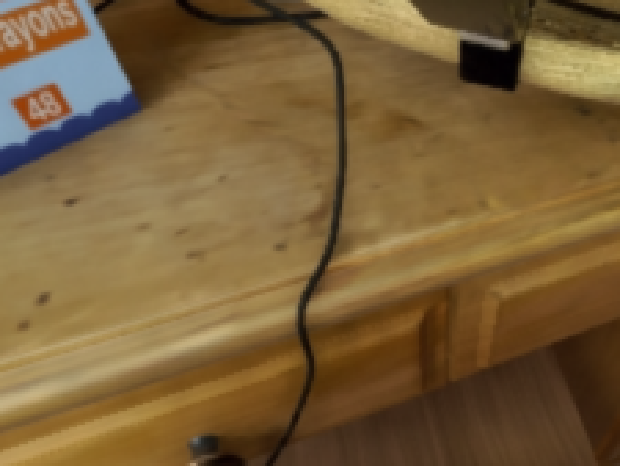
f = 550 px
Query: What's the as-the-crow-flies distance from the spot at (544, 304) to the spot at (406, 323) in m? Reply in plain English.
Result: A string stretched from the spot at (544, 304) to the spot at (406, 323) would measure 0.085 m.
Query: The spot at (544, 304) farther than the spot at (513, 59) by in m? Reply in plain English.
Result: Depth-wise, the spot at (544, 304) exceeds the spot at (513, 59) by 0.103 m.
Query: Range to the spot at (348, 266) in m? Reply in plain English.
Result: In this image, the depth of the spot at (348, 266) is roughly 0.235 m.
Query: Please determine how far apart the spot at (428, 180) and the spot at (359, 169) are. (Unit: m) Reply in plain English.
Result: The spot at (428, 180) and the spot at (359, 169) sit about 0.033 m from each other.
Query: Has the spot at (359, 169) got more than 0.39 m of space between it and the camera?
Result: No
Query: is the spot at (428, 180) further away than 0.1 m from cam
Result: Yes
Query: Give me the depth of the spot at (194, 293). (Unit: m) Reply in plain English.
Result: From where the picture was taken, the spot at (194, 293) is about 0.236 m away.
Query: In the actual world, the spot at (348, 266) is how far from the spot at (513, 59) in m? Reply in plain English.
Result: The segment joining the spot at (348, 266) and the spot at (513, 59) has a length of 0.104 m.
